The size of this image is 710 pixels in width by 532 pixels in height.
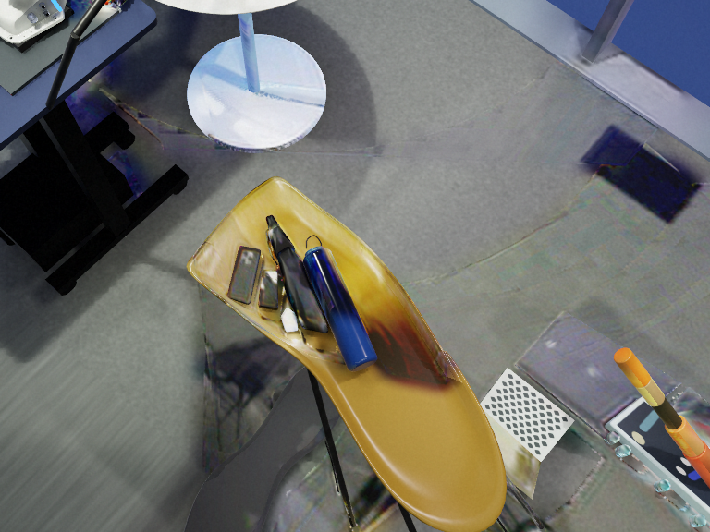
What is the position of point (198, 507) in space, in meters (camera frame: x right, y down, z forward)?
(-0.551, 0.850, 2.716)

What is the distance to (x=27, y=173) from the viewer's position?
2905mm

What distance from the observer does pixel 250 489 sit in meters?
2.713

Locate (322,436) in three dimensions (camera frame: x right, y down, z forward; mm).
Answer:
(-120, 625, 2831)

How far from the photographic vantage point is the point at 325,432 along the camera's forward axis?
2.507m

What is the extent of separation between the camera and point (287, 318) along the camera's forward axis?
2.225m

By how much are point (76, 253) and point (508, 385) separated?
1.721 meters

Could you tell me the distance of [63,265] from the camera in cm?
296.8

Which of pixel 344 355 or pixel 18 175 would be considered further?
pixel 18 175

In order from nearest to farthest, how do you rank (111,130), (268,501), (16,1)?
(16,1), (268,501), (111,130)

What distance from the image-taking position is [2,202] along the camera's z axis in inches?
112.47

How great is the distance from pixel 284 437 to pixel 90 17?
5.286 feet

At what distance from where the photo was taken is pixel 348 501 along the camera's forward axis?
2.694 meters

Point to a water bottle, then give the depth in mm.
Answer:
(352, 346), 2134 mm

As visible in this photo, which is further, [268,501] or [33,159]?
[33,159]

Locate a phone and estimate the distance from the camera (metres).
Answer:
[246,260], 2.294 metres

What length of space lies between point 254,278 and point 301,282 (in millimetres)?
145

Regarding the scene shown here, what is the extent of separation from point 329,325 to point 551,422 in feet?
3.548

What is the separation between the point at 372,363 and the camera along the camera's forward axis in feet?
7.112

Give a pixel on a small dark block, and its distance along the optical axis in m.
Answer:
(268, 290), 2.255 m
